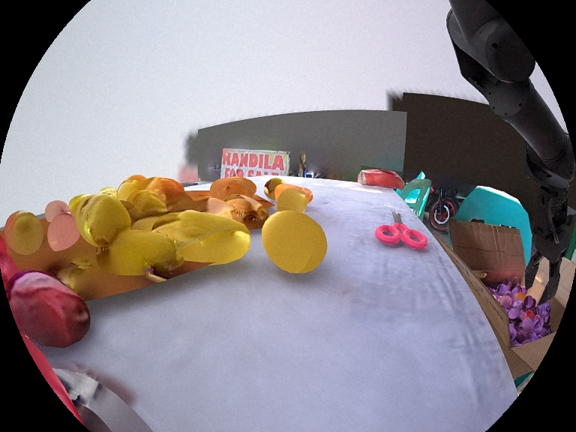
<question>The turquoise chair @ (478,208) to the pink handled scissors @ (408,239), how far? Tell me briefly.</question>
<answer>About 56.6 cm.</answer>
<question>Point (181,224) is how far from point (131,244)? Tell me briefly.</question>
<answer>~3.5 cm</answer>
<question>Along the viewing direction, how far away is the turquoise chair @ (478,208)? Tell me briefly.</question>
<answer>That's 44.0 cm.</answer>
